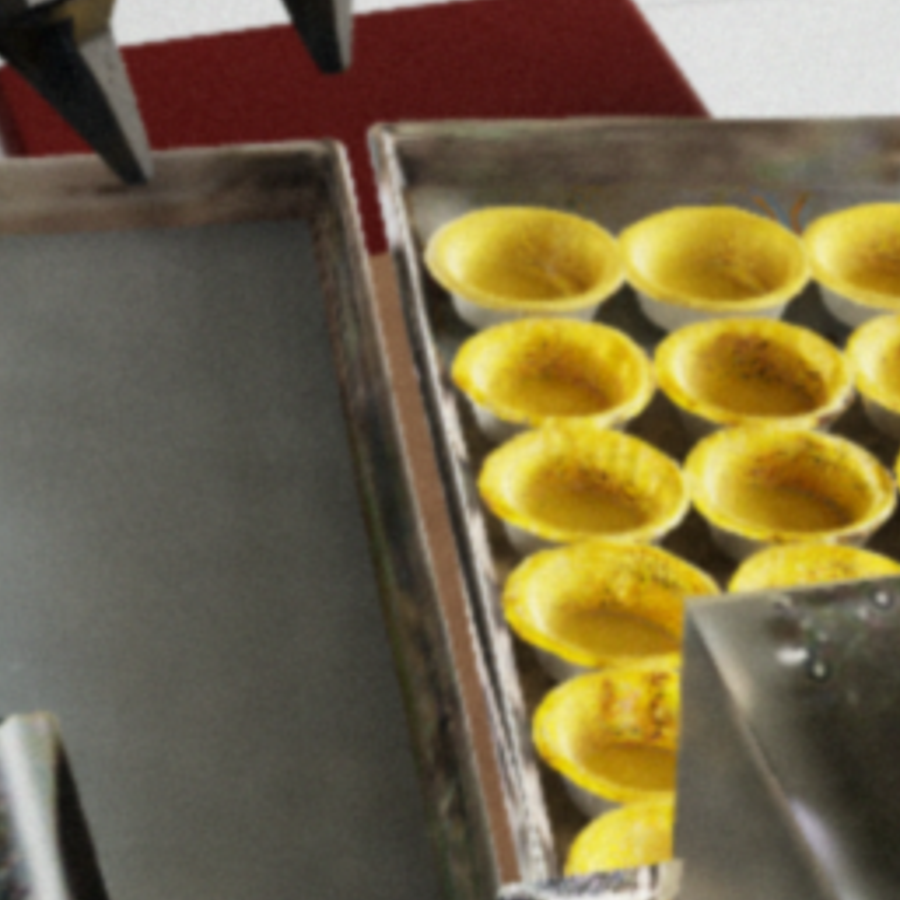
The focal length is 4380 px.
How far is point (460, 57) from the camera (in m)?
1.809
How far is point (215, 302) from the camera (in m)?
1.483
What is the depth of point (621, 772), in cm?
124.4
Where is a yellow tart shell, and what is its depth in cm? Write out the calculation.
Pixel: (509, 397)
Endpoints: (462, 389), (654, 366)
Size in pixels = √((654 − 462)² + (389 − 366)²) = 193 px
Real size ≈ 6.3 cm
Depth = focal length × real size ÷ size in pixels = 4380 × 6.3 ÷ 193 = 143.0 cm
